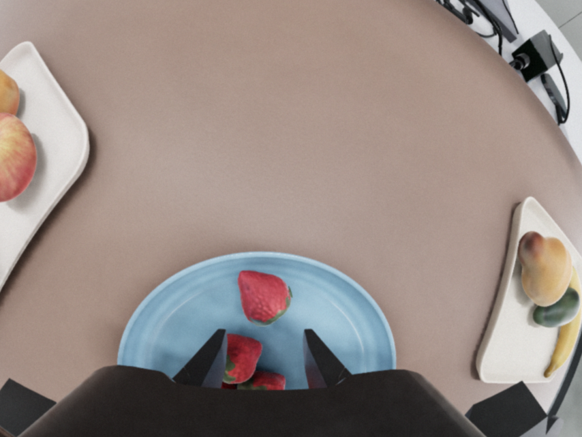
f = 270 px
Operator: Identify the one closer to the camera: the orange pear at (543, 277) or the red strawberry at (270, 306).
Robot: The closer one is the red strawberry.
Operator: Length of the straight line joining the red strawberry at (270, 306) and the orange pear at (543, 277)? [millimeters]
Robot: Roughly 285 millimeters in a straight line.
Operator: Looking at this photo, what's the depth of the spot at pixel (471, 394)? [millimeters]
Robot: Around 218 millimeters.
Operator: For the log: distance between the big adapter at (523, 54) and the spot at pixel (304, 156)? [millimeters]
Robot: My estimate is 433 millimeters.
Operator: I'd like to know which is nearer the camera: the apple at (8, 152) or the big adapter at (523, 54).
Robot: The apple is closer.
